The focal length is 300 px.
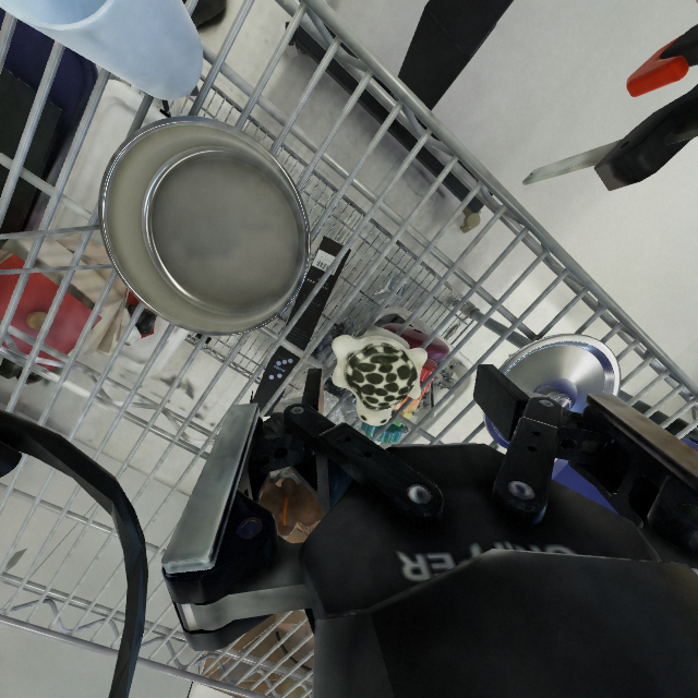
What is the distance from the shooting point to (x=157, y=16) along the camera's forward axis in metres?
0.102

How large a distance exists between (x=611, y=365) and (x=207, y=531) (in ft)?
0.837

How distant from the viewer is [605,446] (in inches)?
4.53

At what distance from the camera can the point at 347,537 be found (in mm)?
71

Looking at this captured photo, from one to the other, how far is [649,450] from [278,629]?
48.41 inches

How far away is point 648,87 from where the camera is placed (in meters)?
0.252

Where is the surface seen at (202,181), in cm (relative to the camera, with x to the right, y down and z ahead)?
(-7.8, -8.8, 15.9)

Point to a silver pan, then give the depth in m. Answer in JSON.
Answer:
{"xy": [193, 181], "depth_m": 0.159}

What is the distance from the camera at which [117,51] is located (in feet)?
0.333

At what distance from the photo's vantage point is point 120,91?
1.556 feet

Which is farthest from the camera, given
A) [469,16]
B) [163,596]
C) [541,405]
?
[163,596]

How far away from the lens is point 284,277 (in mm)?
179

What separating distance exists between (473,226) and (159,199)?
2.600 feet

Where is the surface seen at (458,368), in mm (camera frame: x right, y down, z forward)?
(287, 50, 788)

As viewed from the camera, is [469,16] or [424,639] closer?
[424,639]

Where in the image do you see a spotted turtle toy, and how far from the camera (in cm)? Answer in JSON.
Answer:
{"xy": [381, 374], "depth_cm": 17.7}

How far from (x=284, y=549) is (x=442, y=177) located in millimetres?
184

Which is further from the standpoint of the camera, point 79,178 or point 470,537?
point 79,178

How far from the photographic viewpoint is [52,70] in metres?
0.143
